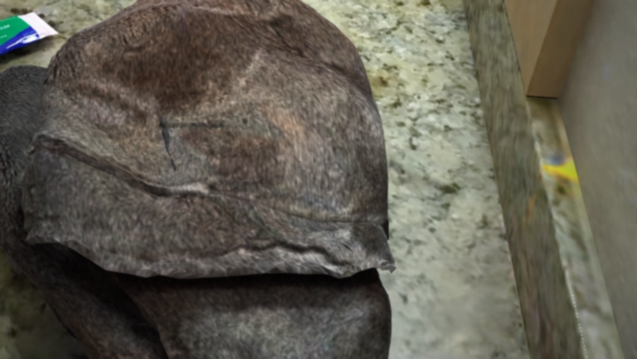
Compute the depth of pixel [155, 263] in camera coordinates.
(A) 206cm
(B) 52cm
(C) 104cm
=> (B) 52cm
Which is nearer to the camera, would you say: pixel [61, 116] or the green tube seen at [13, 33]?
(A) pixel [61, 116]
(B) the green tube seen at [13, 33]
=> (A) pixel [61, 116]
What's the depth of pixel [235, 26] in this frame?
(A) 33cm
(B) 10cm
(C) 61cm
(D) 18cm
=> (C) 61cm
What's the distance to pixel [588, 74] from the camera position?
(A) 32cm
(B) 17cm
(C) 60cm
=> (C) 60cm
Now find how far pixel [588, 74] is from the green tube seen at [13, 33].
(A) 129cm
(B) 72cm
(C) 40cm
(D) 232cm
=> (C) 40cm
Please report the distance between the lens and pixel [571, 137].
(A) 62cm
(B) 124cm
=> (A) 62cm
